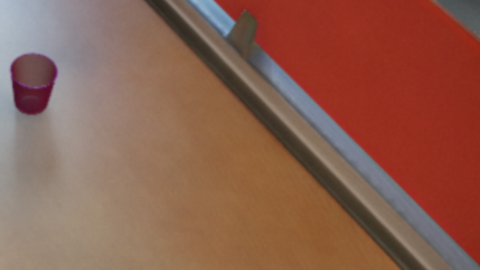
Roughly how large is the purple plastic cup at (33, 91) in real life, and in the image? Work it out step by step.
Physical span ≈ 10.2 cm
Endpoints: (33, 53), (33, 114)
Span in pixels = 114 − 53 = 61 px
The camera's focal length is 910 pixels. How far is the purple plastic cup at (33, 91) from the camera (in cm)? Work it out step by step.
Distance from the camera = focal length × physical span ÷ span in pixels = 910 × 10.2 ÷ 61 = 152.2 cm
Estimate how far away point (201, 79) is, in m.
1.618
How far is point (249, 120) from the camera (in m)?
1.570
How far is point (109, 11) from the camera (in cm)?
170.3
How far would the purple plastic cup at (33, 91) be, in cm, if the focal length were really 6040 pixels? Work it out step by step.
Distance from the camera = focal length × physical span ÷ span in pixels = 6040 × 10.2 ÷ 61 = 1010.0 cm
